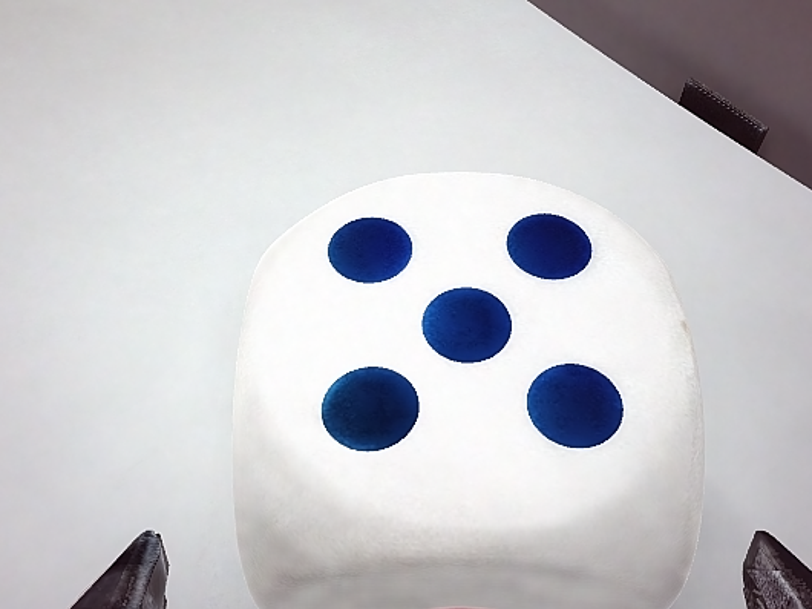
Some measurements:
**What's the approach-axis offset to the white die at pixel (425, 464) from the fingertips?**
0.011 m

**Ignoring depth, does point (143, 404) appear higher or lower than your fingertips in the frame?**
higher

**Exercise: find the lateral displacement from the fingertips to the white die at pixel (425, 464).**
0.004 m left

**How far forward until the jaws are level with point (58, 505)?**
0.065 m

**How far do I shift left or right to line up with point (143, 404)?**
0.083 m left

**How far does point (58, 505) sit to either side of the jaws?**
0.100 m left

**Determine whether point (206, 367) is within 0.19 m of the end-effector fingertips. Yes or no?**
yes

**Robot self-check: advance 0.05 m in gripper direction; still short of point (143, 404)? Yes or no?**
yes

